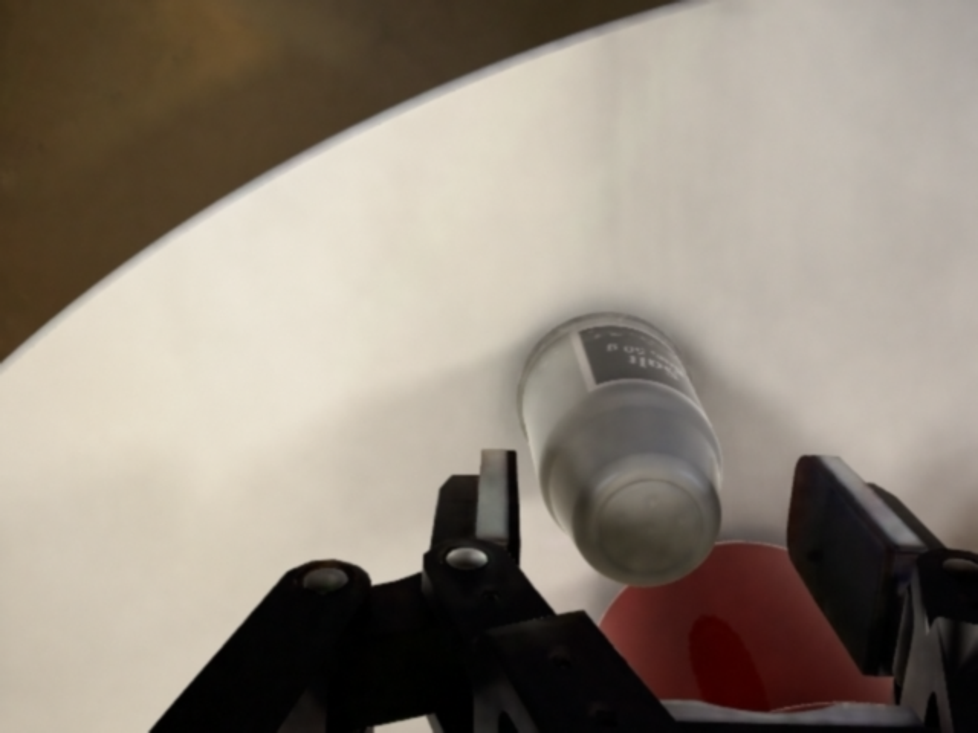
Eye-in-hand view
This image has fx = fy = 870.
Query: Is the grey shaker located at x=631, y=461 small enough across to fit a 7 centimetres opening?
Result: Yes
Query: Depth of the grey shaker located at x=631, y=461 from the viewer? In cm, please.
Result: 15.7 centimetres
